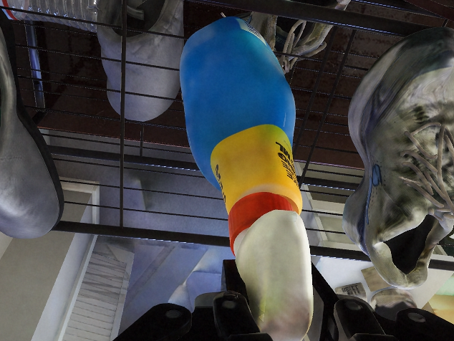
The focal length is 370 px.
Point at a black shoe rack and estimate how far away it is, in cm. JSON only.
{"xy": [172, 236], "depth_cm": 48.3}
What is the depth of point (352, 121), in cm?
37.8
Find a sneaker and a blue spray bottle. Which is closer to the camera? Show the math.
Sneaker: at (394, 205), depth ≈ 35.1 cm
Blue spray bottle: at (236, 162), depth ≈ 20.1 cm
Depths: 20.1 < 35.1
Answer: blue spray bottle
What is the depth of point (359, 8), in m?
0.609
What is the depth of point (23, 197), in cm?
36.0
